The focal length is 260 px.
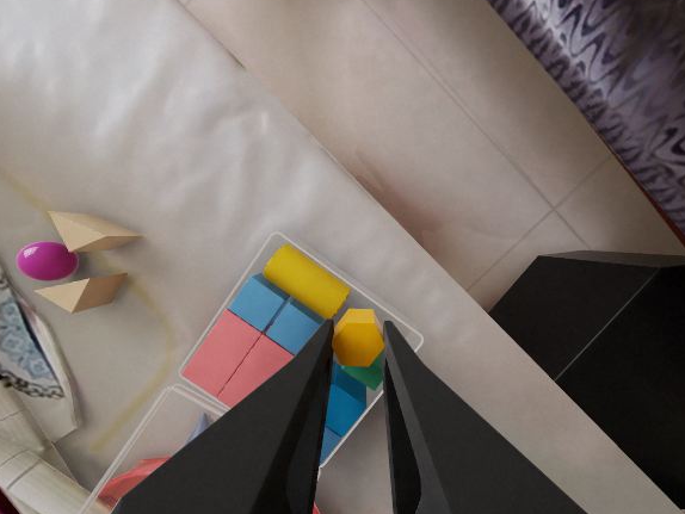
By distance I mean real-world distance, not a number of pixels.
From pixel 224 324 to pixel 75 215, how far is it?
9.1 centimetres

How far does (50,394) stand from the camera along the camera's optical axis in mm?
152

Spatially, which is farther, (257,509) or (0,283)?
(0,283)

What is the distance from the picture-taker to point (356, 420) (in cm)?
11.8

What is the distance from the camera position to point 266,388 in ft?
0.192

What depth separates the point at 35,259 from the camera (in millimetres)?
128

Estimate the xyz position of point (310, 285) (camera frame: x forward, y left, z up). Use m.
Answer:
(0.116, 0.014, -0.014)

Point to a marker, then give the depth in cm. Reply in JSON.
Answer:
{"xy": [17, 417], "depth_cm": 14.7}

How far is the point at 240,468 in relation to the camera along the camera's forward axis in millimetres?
39

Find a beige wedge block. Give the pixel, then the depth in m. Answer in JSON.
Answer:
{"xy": [92, 298], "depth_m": 0.133}

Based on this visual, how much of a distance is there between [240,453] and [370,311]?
0.077m

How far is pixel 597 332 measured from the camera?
289 millimetres

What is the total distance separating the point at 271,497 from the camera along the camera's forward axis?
0.040 meters

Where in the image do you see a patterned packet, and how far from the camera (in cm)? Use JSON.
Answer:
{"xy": [2, 323], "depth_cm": 15.0}

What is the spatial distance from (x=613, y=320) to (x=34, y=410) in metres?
0.517

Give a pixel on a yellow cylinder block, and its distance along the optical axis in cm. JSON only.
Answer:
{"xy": [302, 271], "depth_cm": 11.7}

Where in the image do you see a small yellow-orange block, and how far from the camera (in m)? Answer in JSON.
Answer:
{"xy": [357, 342], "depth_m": 0.099}

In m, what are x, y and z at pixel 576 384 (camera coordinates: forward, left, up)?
(0.292, -0.289, -0.161)

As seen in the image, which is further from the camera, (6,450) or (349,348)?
(6,450)

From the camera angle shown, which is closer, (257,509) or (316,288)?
(257,509)

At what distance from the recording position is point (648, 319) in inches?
11.05

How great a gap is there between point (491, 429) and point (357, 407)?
8.5 centimetres
